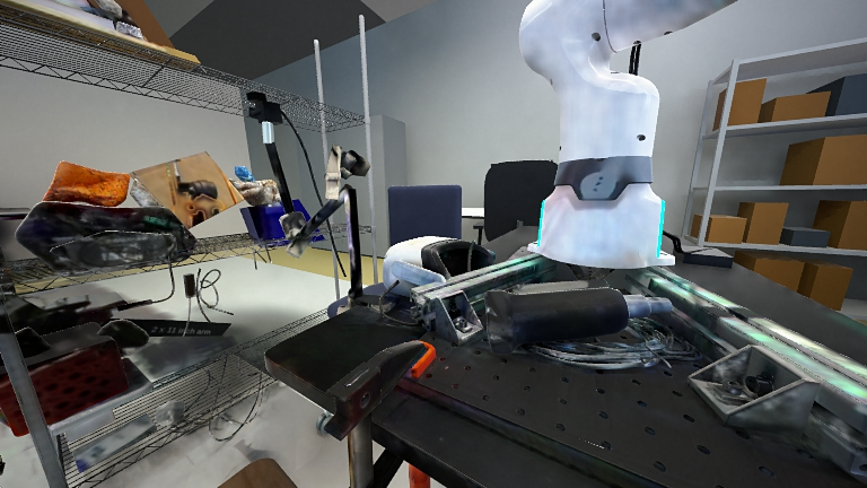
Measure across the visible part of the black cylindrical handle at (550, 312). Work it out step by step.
Physical span ≈ 14.3 cm
Endpoints: (486, 324), (642, 295)
Span in the image = √((642 − 486)² + (324 − 295)²) = 159 px
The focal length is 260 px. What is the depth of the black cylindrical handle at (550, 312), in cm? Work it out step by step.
Distance from the camera = focal length × physical span ÷ span in the image = 260 × 14.3 ÷ 159 = 23.4 cm
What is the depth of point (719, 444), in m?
0.157
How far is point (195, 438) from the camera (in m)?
1.011
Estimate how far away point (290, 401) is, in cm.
118.7
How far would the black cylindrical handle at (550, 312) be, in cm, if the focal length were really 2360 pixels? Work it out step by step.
Distance from the camera = focal length × physical span ÷ span in the image = 2360 × 14.3 ÷ 159 = 212.3 cm
